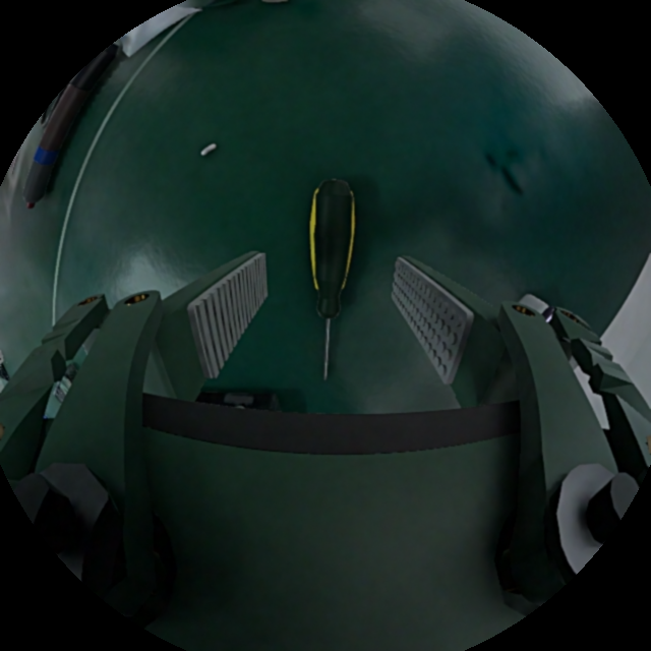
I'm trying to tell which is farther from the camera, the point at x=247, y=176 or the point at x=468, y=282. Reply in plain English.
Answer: The point at x=468, y=282 lies farther out.
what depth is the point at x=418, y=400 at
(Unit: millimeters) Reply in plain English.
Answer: It's roughly 223 mm from the lens.
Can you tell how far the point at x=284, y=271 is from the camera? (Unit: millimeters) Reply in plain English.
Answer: I'd say 169 mm.
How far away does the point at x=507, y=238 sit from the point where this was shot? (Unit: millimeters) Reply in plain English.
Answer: The camera is 149 mm from the point at x=507, y=238.
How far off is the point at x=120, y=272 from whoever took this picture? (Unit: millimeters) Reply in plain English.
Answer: It's 167 mm away.
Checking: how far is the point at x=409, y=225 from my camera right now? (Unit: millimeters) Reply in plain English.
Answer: Roughly 152 mm from the viewpoint.
